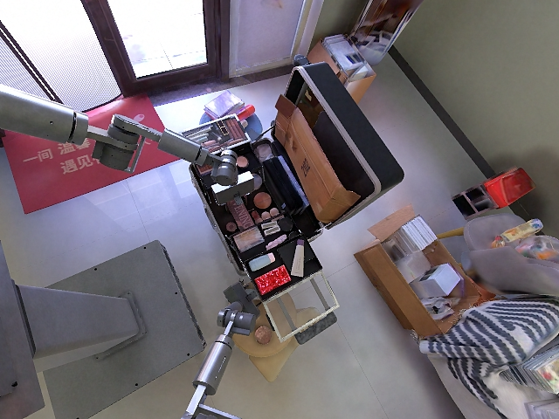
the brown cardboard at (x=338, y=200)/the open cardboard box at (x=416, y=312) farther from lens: open cardboard box
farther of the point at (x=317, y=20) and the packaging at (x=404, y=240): point at (x=317, y=20)
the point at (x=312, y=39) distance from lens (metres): 2.06
